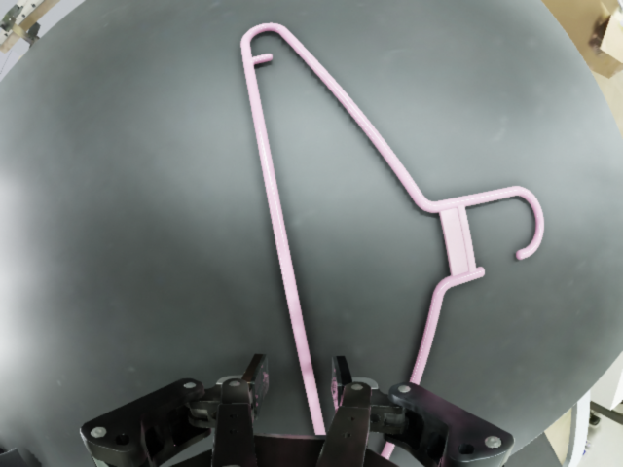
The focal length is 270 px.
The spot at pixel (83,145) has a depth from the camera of 172 millimetres.
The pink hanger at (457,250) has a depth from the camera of 157 millimetres.
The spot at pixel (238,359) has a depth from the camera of 160 millimetres.
